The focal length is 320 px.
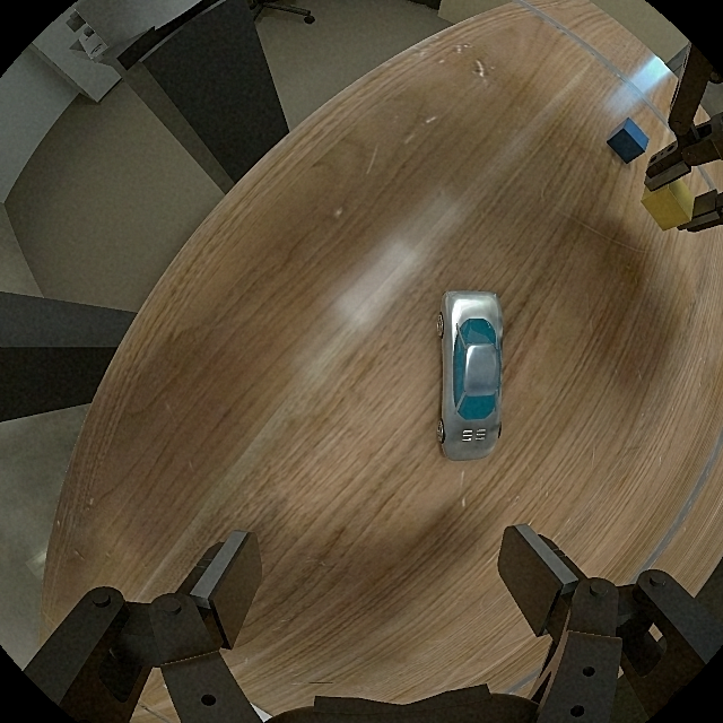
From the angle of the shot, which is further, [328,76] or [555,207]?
[328,76]

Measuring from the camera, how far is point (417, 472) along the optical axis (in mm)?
165

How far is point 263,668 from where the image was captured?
0.171 metres

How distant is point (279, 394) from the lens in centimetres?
16.3

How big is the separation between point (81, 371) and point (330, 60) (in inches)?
61.53

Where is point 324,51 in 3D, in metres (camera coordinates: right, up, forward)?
(-0.175, 1.476, 0.983)

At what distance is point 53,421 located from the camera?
0.683 m

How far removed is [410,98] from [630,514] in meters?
0.349

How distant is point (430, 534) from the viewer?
166 mm

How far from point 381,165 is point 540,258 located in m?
0.108

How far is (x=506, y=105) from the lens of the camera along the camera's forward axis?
0.157 metres

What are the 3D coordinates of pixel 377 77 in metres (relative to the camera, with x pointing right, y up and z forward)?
(0.011, 0.195, 0.156)

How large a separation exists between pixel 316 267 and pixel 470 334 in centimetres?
8.5

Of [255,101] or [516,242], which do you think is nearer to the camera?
[516,242]

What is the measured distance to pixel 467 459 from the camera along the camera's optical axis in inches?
6.15

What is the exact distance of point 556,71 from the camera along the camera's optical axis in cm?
15.4
